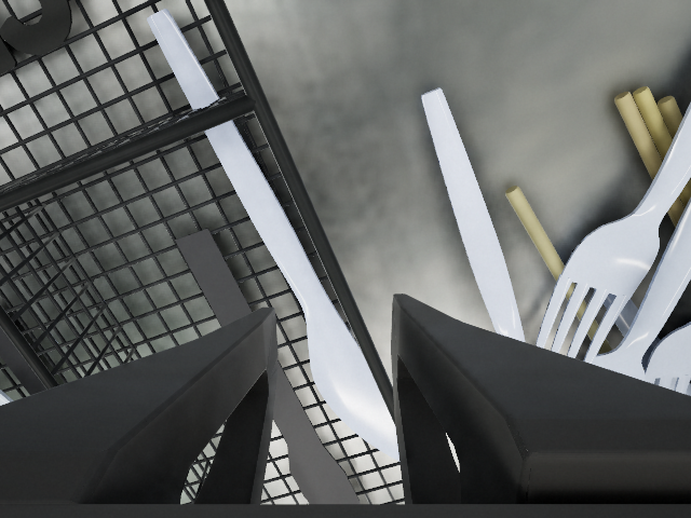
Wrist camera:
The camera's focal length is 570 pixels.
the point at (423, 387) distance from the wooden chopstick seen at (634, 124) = 12.8 cm
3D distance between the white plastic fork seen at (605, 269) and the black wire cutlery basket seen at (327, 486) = 13.5 cm
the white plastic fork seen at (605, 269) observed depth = 18.5 cm
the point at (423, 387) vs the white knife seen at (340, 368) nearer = the point at (423, 387)
